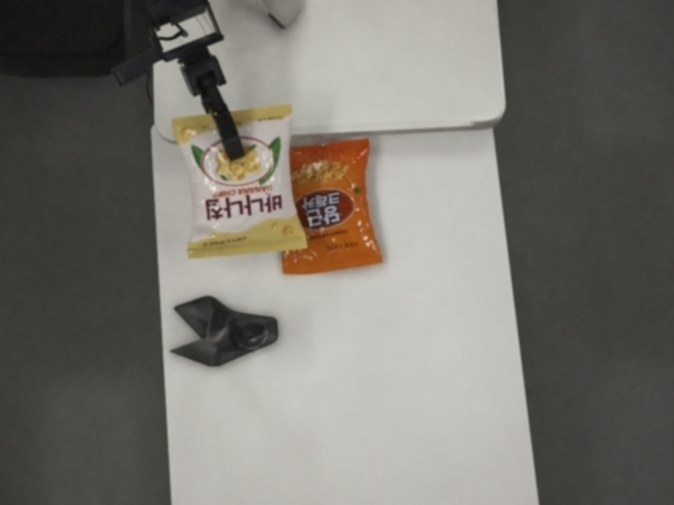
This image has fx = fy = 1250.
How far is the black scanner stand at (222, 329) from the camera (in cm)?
207.7
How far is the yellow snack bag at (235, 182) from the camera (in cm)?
196.8
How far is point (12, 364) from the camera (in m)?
2.785
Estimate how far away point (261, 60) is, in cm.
215.1
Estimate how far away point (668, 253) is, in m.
2.858
